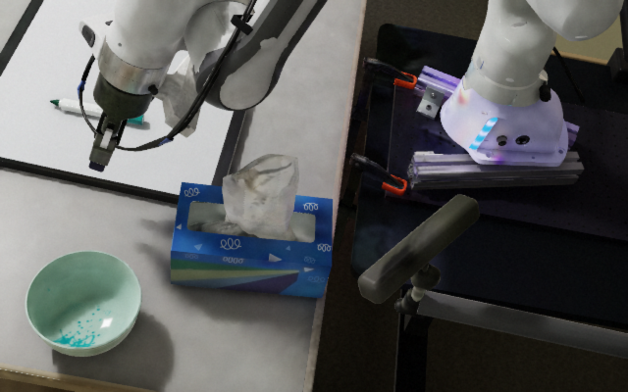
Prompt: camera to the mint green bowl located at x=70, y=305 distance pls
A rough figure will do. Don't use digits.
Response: one hundred fifteen centimetres

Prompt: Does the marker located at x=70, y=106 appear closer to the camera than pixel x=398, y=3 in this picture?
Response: yes

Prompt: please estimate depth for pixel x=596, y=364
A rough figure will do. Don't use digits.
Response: two hundred ten centimetres

